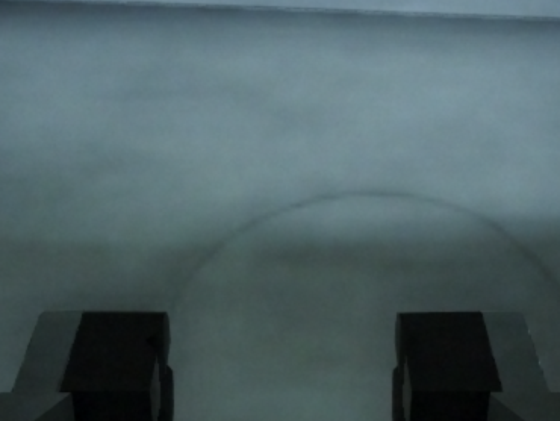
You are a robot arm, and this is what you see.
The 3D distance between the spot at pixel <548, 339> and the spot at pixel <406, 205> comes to 3.1 cm.
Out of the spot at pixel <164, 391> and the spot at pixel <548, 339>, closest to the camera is the spot at pixel <164, 391>.
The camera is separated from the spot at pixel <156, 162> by 14.2 cm.
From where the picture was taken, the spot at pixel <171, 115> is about 13.9 cm away.
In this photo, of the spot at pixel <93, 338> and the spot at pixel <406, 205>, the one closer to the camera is the spot at pixel <93, 338>.
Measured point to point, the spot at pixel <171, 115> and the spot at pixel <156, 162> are 0.7 cm apart.
